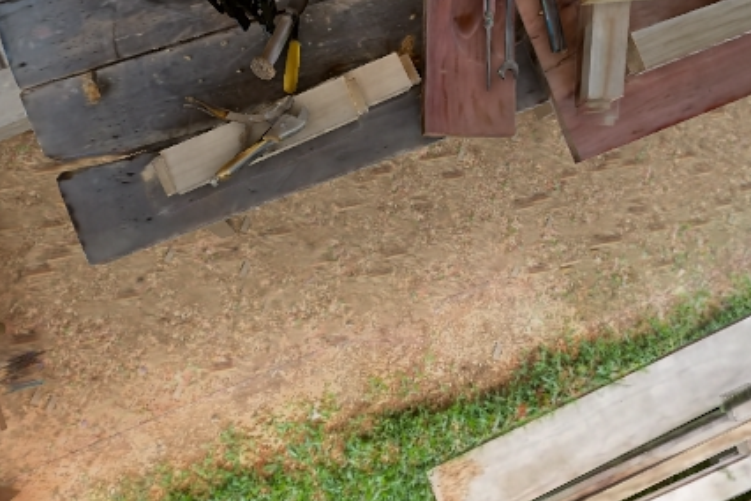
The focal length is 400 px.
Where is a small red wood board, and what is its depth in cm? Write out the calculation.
Pixel: (446, 37)
Edges: (423, 52), (504, 52)
Size in pixels = 504 - 423 = 81 px
Real size ≈ 17.1 cm
Distance = focal length × real size / size in pixels = 400 × 17.1 / 81 = 84.4 cm
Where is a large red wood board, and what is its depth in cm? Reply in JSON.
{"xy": [589, 134], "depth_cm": 86.0}
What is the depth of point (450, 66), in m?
0.824
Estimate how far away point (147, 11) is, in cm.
79.9
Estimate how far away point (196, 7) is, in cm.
81.0
